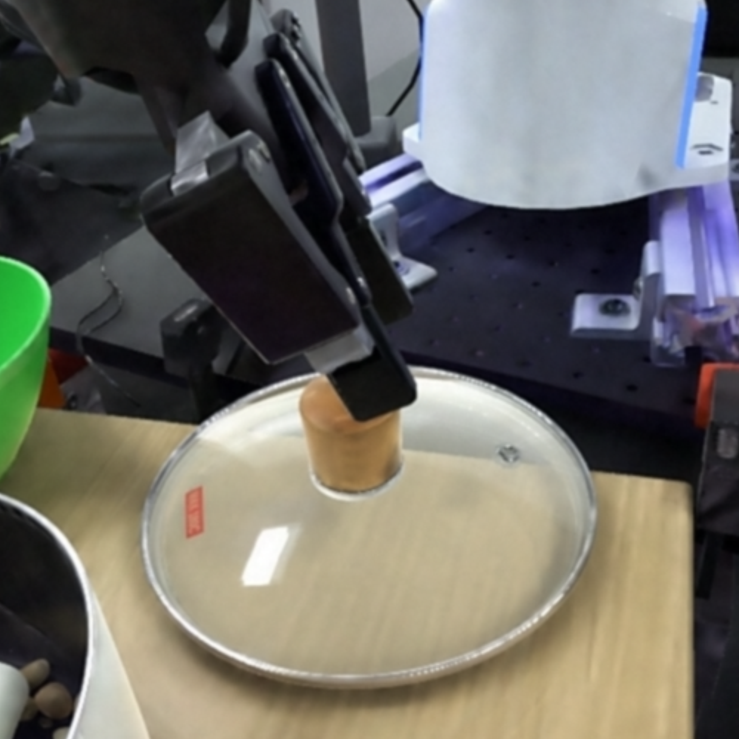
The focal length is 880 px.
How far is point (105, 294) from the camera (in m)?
0.575
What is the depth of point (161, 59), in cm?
20.4
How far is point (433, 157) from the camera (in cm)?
49.6
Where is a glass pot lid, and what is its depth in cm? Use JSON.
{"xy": [393, 577], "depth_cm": 28.5}
